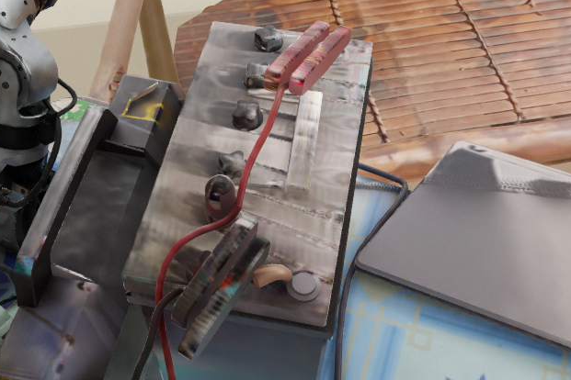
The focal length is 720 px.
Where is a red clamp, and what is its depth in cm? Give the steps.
Pixel: (314, 61)
Opposite edges: (292, 43), (323, 74)
Span in the image = √((323 - 292)² + (74 - 43)²) = 44 px
Real span ≈ 3.3 cm
Depth = focal length · real span / span in the image = 720 · 3.3 / 44 = 54.0 cm
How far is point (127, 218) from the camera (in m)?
0.557
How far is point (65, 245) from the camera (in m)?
0.540
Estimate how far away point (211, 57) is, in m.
0.585
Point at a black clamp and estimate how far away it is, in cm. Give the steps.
Pixel: (224, 261)
Opposite edges: (174, 323), (270, 243)
Span in the image = √((270 - 174)² + (323 - 243)²) = 125 px
Real span ≈ 7.6 cm
Depth = focal length · real span / span in the image = 720 · 7.6 / 125 = 43.8 cm
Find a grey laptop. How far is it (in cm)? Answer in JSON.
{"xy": [497, 256], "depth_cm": 70.1}
